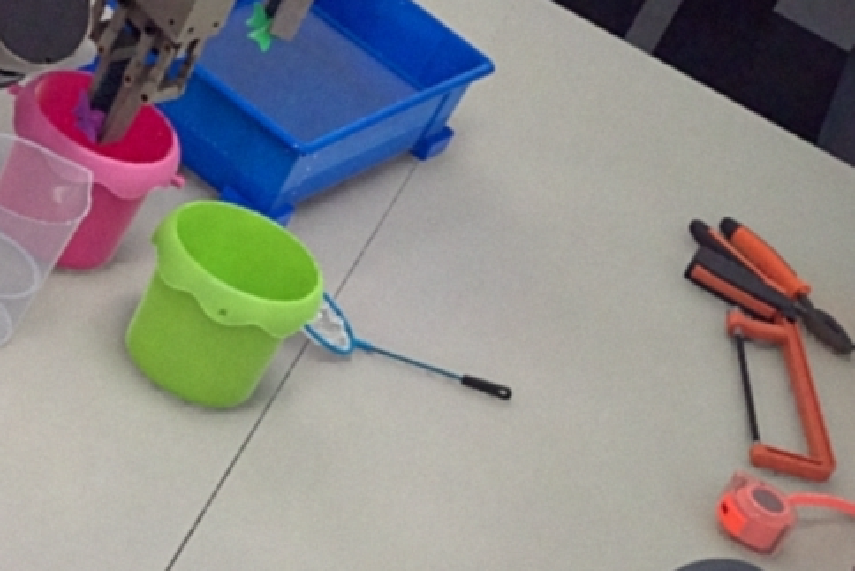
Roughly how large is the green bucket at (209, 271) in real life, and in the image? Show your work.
True span ≈ 13.6 cm
Edge pixels: (147, 376), (277, 224)
Apparent span = √((277 - 147)² + (376 - 224)²) = 200 px
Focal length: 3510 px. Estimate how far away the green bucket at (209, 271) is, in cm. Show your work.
Distance = focal length · true span / apparent span = 3510 · 13.6 / 200 = 238.7 cm
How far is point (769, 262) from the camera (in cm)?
278.1
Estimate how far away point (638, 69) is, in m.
3.003
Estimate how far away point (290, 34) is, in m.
2.580
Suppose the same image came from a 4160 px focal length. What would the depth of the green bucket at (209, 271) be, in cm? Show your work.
Distance = focal length · true span / apparent span = 4160 · 13.6 / 200 = 282.9 cm
